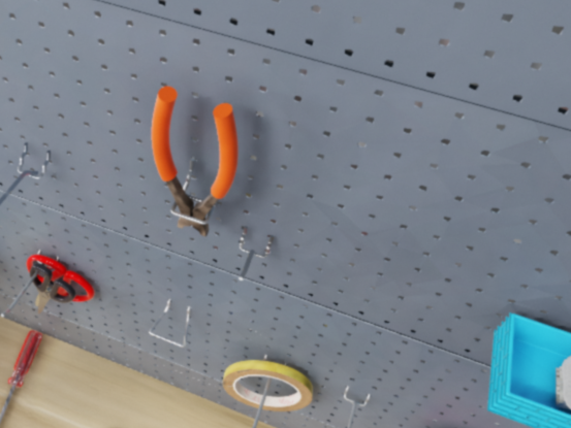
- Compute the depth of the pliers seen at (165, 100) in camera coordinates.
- 402mm
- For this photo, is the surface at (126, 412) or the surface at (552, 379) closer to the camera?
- The surface at (552, 379)
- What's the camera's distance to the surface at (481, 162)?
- 417mm
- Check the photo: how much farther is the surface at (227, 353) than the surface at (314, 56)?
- 411mm
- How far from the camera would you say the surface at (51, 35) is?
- 434mm
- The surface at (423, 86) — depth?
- 380mm
